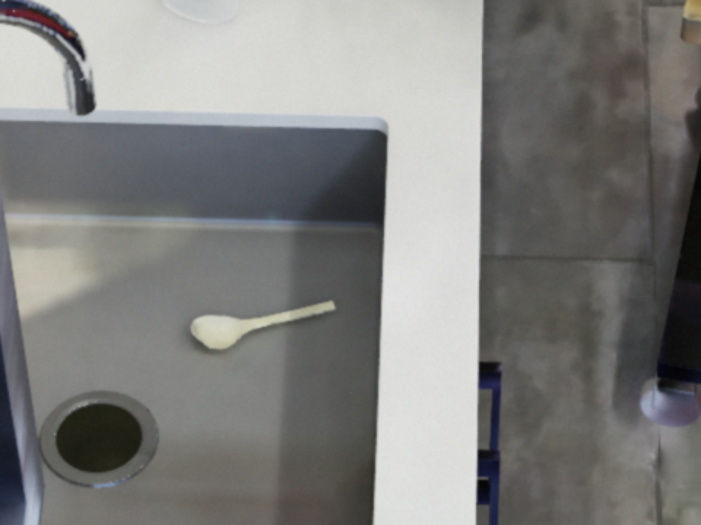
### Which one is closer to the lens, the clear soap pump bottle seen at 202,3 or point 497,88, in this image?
The clear soap pump bottle seen at 202,3.

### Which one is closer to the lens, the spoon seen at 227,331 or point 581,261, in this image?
The spoon seen at 227,331.

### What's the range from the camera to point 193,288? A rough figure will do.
Approx. 3.0m.

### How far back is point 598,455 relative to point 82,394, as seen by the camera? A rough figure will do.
Approx. 0.8m.

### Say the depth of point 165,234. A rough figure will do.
Approx. 3.0m.

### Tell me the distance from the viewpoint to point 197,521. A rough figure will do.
Approx. 2.8m.

